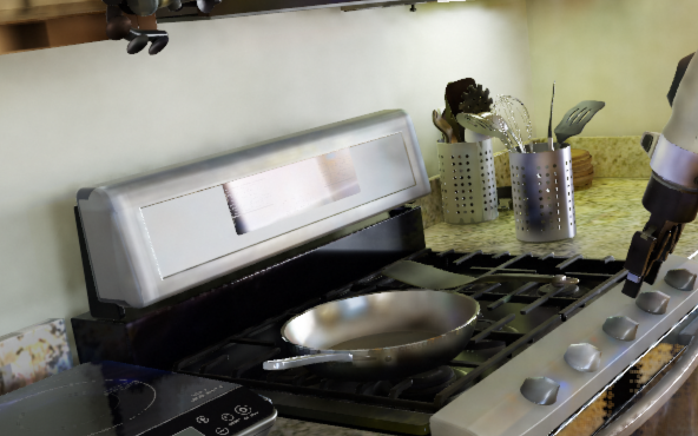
Straight-line distance, point column 205, row 174 to the silver perforated utensil holder @ column 531, row 172: 0.7 m.
Out of the silver frying pan @ column 412, row 335 and the silver perforated utensil holder @ column 531, row 172, closest to the camera is the silver frying pan.
The distance from the camera to the stovetop @ column 515, row 338 is 1.5 m.
The distance separating point column 178, row 304 and the stovetop @ column 515, row 338 is roughly 0.5 m.
Point column 71, row 343 is at a depth of 1.6 m.
The range from the camera to point column 74, row 316 is 1.6 m.
In camera coordinates, point column 178, row 304 has a depth of 1.6 m.
The distance between the lens and point column 205, row 174 is 1.6 m.
